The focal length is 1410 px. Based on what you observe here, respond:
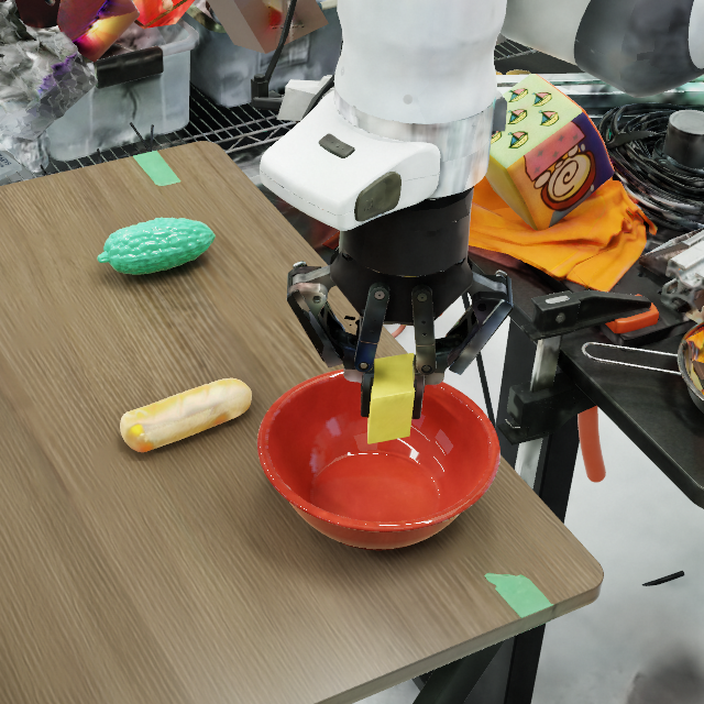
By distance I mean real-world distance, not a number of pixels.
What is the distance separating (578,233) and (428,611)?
368mm

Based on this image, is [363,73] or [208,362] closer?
[363,73]

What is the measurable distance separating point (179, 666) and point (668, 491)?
1236 mm

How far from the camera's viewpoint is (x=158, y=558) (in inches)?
35.81

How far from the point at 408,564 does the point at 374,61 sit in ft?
1.138

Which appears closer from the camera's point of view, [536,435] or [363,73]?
[363,73]

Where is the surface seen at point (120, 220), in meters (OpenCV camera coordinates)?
(-0.200, -0.113, 1.219)

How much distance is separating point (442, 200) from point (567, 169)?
0.343m

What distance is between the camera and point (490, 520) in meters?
0.949

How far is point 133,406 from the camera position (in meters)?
1.026

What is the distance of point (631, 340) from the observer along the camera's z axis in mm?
1033

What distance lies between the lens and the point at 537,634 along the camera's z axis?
54.42 inches

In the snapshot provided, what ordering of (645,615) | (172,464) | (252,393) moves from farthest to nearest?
(645,615) > (252,393) > (172,464)

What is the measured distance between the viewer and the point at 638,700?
5.472 feet

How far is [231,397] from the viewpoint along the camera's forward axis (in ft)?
3.307

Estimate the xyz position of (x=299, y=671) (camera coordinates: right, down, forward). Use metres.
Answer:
(-0.031, 0.190, 0.842)

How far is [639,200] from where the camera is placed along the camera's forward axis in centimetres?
113.9

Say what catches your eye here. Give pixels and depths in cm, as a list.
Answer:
- yellow bread roll (163, 420): 98.4 cm
- metal strainer (684, 350): 100.0 cm
- yellow block (388, 417): 88.2 cm
- black clamp (540, 398): 104.3 cm
- green bumpy oval toy (144, 245): 112.8 cm
- colourful cube (567, 155): 108.7 cm
